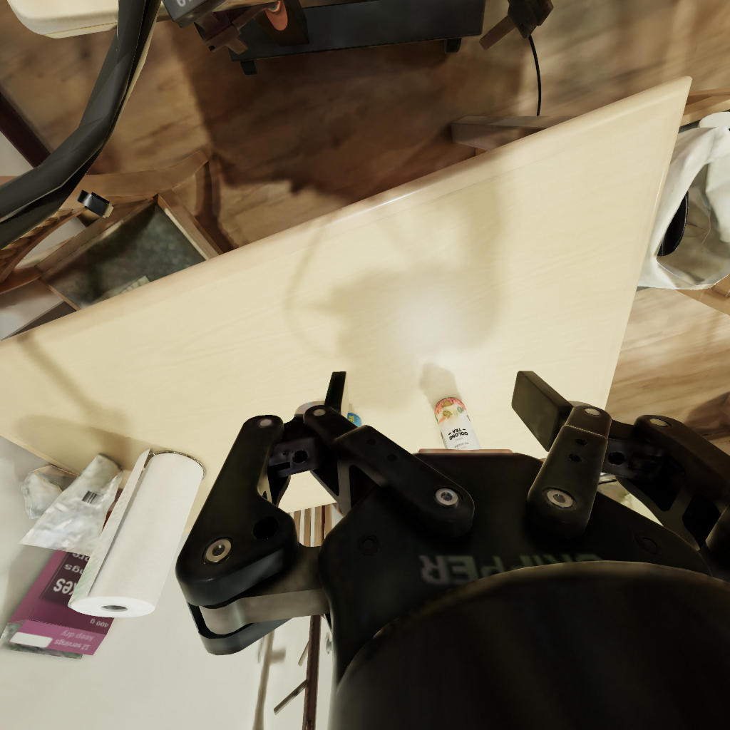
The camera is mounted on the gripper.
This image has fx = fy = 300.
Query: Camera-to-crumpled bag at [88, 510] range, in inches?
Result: 27.2
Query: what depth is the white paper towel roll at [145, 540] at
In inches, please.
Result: 23.0
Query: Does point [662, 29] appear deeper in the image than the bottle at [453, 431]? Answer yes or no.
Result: Yes.
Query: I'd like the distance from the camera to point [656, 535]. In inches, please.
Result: 2.6
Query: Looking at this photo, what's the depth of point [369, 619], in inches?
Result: 2.1
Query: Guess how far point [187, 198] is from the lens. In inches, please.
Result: 41.7
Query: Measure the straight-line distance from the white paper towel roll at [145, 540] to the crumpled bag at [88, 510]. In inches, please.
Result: 9.2
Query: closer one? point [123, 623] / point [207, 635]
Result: point [207, 635]
